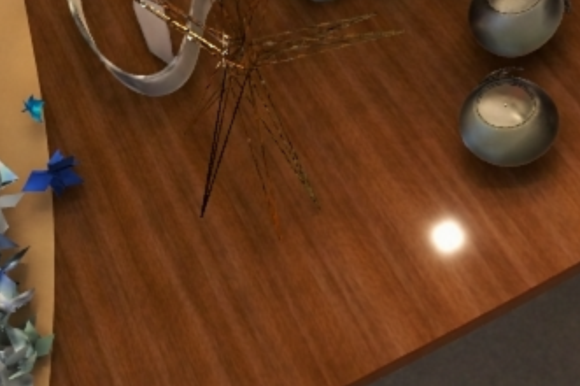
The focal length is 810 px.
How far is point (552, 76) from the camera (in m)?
0.607
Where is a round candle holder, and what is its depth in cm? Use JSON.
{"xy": [498, 150], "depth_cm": 55.4}
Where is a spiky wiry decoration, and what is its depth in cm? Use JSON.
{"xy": [205, 199], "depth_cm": 54.0}
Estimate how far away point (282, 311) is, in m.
0.616
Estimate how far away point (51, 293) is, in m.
0.701
